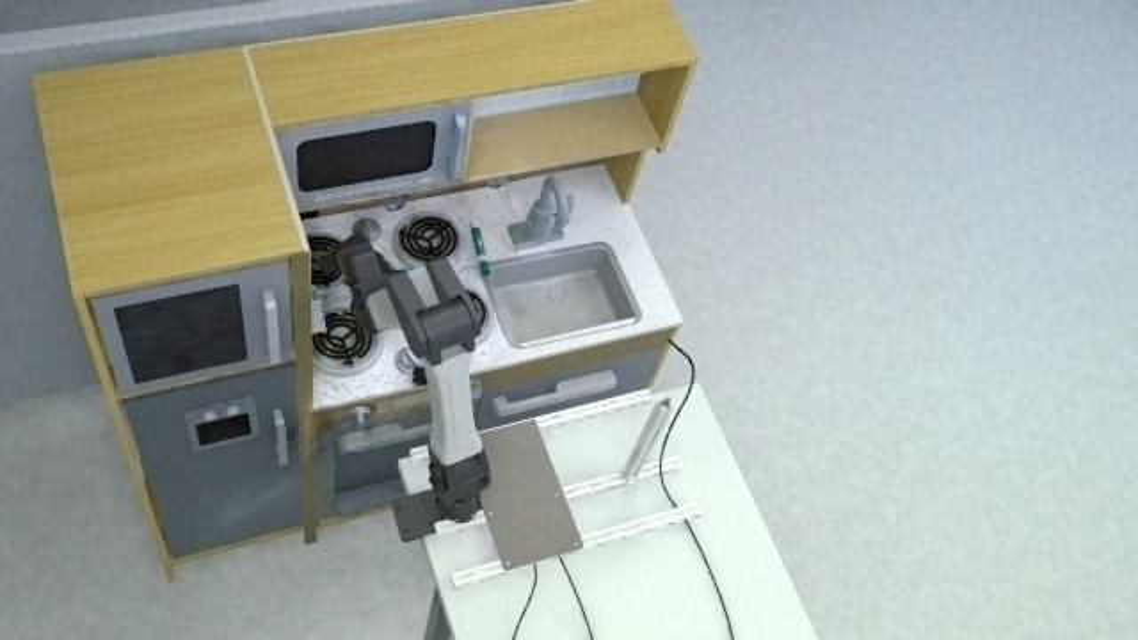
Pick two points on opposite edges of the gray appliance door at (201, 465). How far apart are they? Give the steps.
Physical size ~ 25.1 cm
Opposite edges: (147, 479), (298, 441)
Size in pixels = sqrt((298 - 147)**2 + (479 - 441)**2) = 156 px
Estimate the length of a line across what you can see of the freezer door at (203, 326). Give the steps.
Physical size ~ 24.9 cm
Opposite edges: (105, 346), (289, 309)
Size in pixels = sqrt((289 - 105)**2 + (346 - 309)**2) = 188 px
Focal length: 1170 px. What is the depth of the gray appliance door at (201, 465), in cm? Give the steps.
Depth = focal length * physical size / size in pixels = 1170 * 25.1 / 156 = 188.2 cm
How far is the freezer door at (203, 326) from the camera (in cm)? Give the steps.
Depth = focal length * physical size / size in pixels = 1170 * 24.9 / 188 = 155.0 cm
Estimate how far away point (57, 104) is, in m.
1.630
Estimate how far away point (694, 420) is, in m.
2.002
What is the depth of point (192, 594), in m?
2.351
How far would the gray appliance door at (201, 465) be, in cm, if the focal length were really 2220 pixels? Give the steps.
Depth = focal length * physical size / size in pixels = 2220 * 25.1 / 156 = 357.2 cm
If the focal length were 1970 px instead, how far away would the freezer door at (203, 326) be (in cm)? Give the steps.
Depth = focal length * physical size / size in pixels = 1970 * 24.9 / 188 = 260.9 cm
